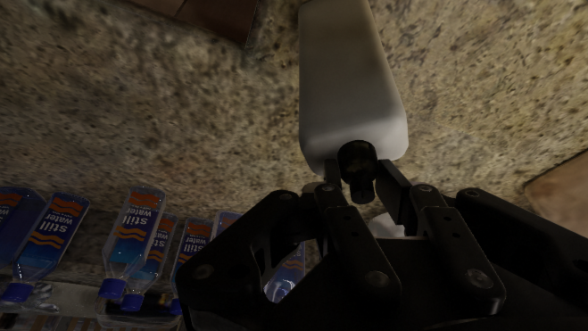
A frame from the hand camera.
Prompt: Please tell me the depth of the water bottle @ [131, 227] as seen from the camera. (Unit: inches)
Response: Approximately 19 inches

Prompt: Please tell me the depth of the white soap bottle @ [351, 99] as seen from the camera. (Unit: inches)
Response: Approximately 7 inches

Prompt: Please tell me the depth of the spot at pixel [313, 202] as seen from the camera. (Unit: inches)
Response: Approximately 5 inches

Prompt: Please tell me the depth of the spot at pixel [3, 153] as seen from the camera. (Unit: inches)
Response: Approximately 18 inches

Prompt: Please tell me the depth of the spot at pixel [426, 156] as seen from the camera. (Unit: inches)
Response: Approximately 17 inches

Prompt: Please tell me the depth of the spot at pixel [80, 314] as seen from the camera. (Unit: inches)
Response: Approximately 32 inches

